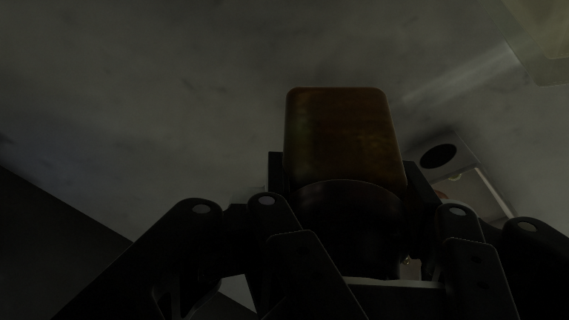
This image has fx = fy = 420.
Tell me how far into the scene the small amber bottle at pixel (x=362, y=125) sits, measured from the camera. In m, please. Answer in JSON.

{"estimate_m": 0.159}

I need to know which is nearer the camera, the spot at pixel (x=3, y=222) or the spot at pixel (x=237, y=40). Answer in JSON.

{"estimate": "spot at pixel (x=237, y=40)"}

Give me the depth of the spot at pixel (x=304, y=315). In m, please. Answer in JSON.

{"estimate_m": 0.080}

